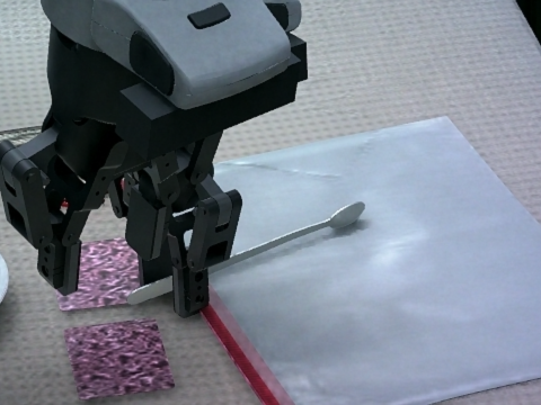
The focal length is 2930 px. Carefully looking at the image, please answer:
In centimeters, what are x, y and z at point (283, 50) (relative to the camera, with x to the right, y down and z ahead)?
(0.6, -7.2, 137.7)

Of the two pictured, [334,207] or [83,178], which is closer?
[83,178]

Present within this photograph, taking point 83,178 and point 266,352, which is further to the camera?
point 266,352

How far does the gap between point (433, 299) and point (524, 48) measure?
1.250 feet

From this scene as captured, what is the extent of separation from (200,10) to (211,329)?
0.477 meters

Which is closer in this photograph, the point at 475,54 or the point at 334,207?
the point at 334,207

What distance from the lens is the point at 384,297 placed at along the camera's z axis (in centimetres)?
184.0

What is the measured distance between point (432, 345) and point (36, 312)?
0.838 feet

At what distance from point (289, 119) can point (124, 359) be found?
1.119 feet

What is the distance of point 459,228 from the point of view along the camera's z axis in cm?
191.5

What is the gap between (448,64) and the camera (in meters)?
2.144

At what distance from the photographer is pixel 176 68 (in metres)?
1.350

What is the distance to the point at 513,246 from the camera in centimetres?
189.0

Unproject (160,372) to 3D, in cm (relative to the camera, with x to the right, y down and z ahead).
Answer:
(-6.7, 10.3, 177.4)

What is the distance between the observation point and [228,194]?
5.775 feet

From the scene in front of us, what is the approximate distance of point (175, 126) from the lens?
4.497 feet

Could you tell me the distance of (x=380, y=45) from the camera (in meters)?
2.179
